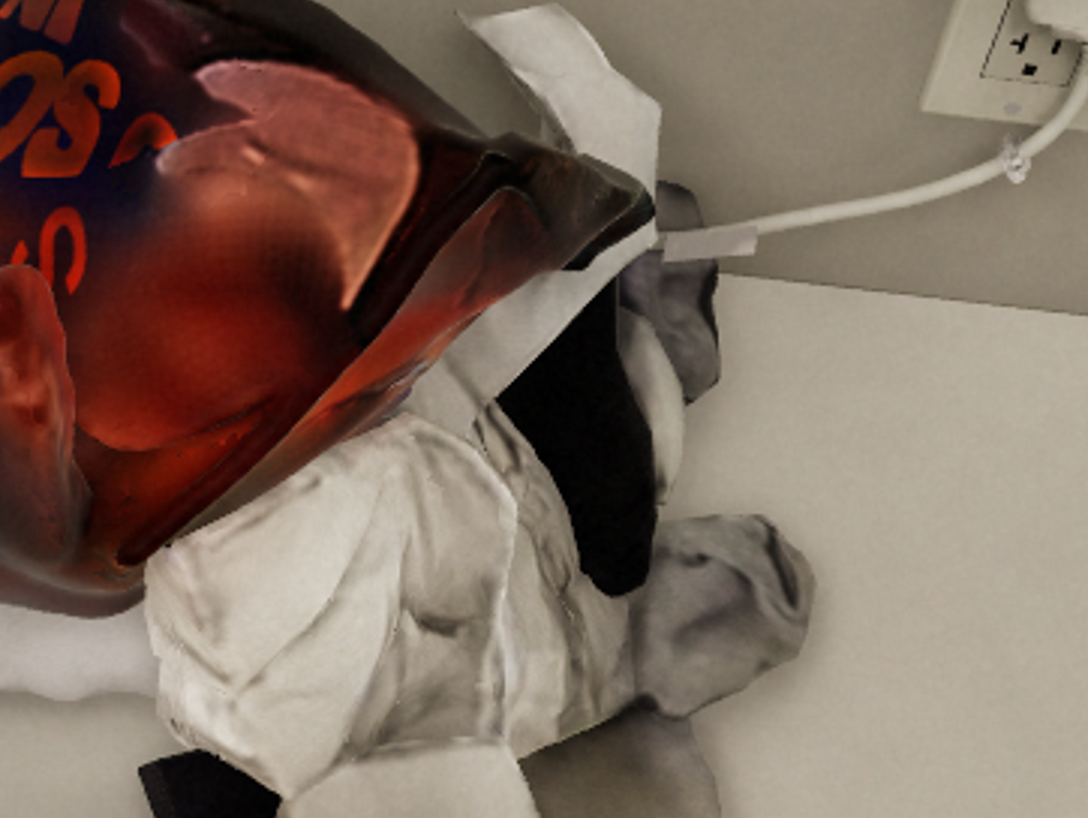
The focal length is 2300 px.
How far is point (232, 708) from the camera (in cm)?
69.2
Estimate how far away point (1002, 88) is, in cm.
87.6
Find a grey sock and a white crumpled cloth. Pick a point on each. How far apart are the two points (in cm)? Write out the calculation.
Grey sock: pixel (731, 590), depth ≈ 82.9 cm
White crumpled cloth: pixel (302, 578), depth ≈ 66.0 cm
Difference in the image plane ≈ 14.5 cm
Depth difference = 82.9 − 66.0 = 16.9 cm
Straight-line distance = √(difference in the image plane² + depth difference²) = √(14.5² + 16.9²) = 22.3 cm
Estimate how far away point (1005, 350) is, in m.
0.957
